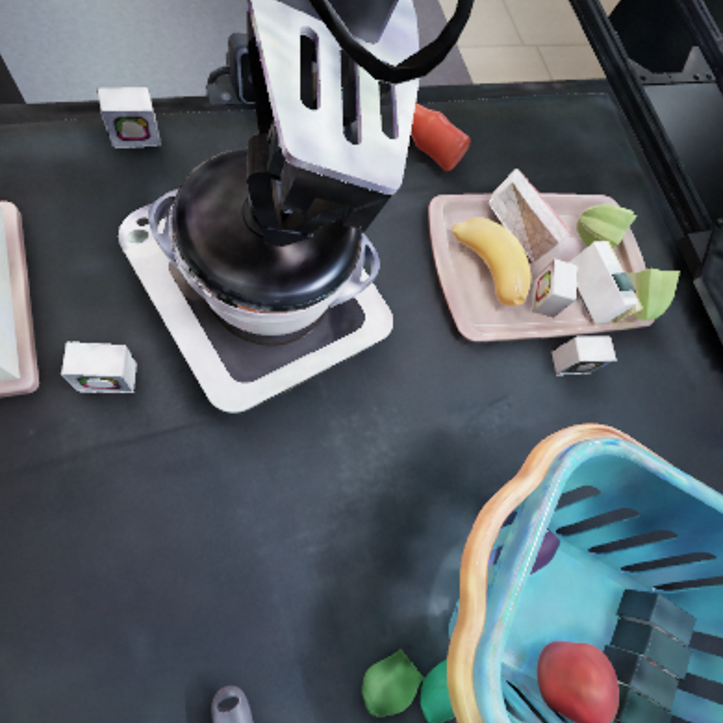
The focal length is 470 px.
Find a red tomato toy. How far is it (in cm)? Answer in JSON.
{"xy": [584, 683], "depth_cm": 31.6}
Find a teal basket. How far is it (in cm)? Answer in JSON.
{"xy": [499, 614], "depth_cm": 23.6}
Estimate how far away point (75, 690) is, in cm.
29.2
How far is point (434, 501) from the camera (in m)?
0.377
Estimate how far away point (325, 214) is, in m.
0.222
